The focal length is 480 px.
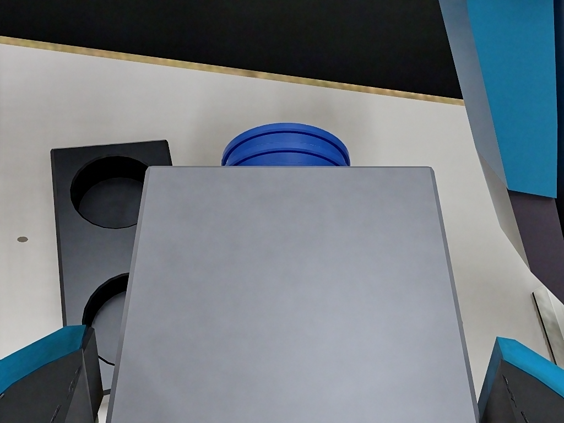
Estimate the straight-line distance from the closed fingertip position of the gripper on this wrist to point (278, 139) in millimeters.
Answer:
69

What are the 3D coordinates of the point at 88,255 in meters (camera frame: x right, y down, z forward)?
(-0.097, 0.022, 0.242)

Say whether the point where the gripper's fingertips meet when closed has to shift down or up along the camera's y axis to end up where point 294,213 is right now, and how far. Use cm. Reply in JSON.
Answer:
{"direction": "up", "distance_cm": 3.7}

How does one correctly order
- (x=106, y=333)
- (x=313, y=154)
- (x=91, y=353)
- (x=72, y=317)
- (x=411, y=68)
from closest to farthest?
1. (x=91, y=353)
2. (x=313, y=154)
3. (x=72, y=317)
4. (x=106, y=333)
5. (x=411, y=68)

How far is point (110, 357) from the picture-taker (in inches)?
9.61

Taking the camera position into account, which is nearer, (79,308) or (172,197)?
(172,197)

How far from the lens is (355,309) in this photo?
9.9 centimetres

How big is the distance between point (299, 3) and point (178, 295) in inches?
16.07

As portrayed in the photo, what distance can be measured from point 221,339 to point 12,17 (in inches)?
19.12

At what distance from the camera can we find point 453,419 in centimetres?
8.9

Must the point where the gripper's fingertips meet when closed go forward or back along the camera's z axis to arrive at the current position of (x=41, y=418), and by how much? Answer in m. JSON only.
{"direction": "back", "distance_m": 0.031}

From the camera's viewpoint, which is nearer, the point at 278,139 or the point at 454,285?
the point at 454,285

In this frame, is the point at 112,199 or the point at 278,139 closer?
the point at 278,139

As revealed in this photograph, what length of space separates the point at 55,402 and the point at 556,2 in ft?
0.438

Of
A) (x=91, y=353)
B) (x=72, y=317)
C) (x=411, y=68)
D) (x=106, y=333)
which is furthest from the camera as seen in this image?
(x=411, y=68)

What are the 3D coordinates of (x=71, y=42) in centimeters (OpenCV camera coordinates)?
(-21.1, -16.9, 48.4)

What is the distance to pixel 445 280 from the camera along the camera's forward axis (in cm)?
10.2

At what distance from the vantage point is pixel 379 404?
0.295 feet

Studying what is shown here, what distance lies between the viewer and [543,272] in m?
0.150

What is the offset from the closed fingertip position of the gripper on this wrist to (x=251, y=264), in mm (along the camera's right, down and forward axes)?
(-9, -26, 1)

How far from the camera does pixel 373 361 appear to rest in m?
0.094

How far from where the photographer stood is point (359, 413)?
0.089 metres

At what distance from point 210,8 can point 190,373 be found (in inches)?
16.72

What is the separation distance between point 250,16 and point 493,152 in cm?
37.7

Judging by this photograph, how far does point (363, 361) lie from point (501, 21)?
8.3 centimetres

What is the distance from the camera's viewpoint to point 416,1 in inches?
17.68

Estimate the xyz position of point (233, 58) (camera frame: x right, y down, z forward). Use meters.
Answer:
(-0.051, -0.161, 0.507)
